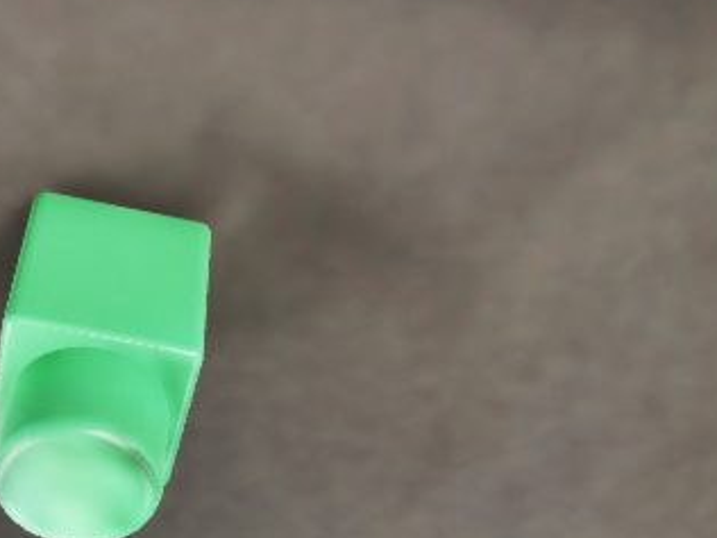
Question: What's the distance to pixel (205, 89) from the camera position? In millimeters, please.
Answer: Approx. 221mm

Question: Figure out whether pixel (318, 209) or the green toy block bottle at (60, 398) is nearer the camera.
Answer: The green toy block bottle at (60, 398)

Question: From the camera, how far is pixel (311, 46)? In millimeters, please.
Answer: Approx. 218mm

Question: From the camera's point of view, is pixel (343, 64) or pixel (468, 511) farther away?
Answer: Pixel (468, 511)

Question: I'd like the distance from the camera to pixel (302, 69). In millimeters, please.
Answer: Approx. 220mm

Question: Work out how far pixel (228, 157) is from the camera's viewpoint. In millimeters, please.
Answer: Approx. 229mm

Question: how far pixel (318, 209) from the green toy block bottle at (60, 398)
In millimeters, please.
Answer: Approx. 62mm

